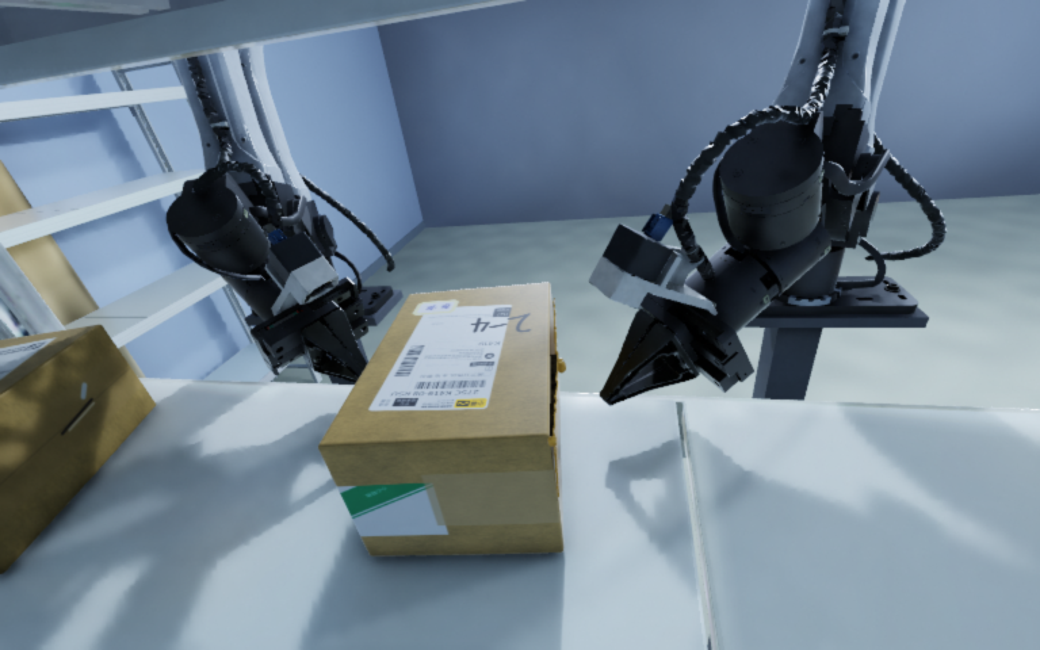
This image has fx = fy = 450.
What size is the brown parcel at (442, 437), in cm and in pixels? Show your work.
Real size ~ 21.0 cm
Endpoints: (440, 291), (444, 555)
Apparent size = sqrt((444 - 440)**2 + (555 - 291)**2) = 264 px
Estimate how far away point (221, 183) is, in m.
0.387
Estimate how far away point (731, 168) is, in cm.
28.7
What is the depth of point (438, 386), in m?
0.287
